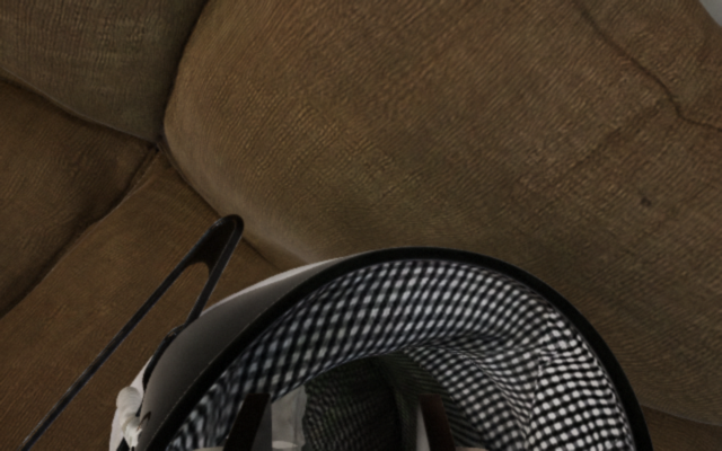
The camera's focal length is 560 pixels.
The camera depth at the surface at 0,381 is 24.2 inches.
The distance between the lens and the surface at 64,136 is 26.2 inches.
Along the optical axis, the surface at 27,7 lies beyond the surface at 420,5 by 3.8 inches.
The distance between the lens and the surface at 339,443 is 26.8 inches.
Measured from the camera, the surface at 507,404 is 15.2 inches away.
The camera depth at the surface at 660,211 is 17.4 inches.
